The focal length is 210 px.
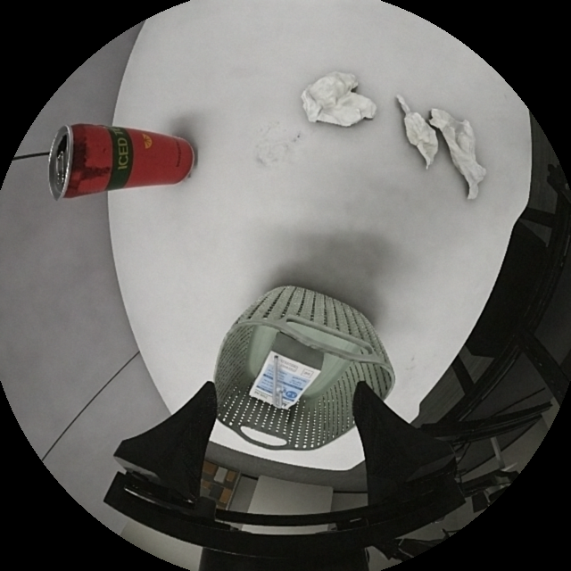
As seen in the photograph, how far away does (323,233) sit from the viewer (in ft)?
0.643

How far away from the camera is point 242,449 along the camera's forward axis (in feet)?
1.627

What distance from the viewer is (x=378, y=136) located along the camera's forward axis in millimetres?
144

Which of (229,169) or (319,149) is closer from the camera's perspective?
(319,149)

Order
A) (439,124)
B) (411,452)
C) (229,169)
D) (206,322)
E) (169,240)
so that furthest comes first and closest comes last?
1. (206,322)
2. (169,240)
3. (229,169)
4. (439,124)
5. (411,452)

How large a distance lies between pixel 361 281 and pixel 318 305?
0.209 feet

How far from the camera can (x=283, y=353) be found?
0.222 meters

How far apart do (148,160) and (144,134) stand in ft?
0.085

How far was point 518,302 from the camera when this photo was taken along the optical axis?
33.6 cm

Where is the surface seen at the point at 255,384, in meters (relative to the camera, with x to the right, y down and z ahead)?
(-0.040, 0.132, 0.252)

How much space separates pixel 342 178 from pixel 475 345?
2.195ft

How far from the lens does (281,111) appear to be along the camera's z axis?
0.150 metres

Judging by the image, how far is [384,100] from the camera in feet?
0.409

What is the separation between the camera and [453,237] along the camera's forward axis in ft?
0.540

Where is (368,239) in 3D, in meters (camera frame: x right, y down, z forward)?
(0.082, -0.045, 0.189)

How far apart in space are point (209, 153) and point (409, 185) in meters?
0.206

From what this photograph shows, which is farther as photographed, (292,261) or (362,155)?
(292,261)
